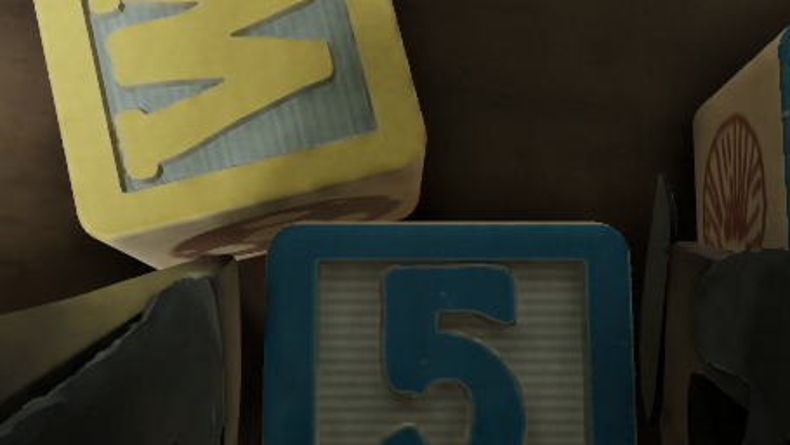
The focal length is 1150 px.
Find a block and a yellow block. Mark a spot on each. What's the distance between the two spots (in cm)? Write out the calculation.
Block: at (424, 346), depth ≈ 9.4 cm
Yellow block: at (217, 19), depth ≈ 9.9 cm
Gap in the image plane ≈ 3.3 cm
Depth gap = 9.9 - 9.4 = 0.5 cm
Straight-line distance = sqrt(gap in the image plane^2 + depth gap^2) = sqrt(3.3^2 + 0.5^2) = 3.3 cm
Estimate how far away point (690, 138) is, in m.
0.128
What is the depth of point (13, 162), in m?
0.128
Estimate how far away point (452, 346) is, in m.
0.094
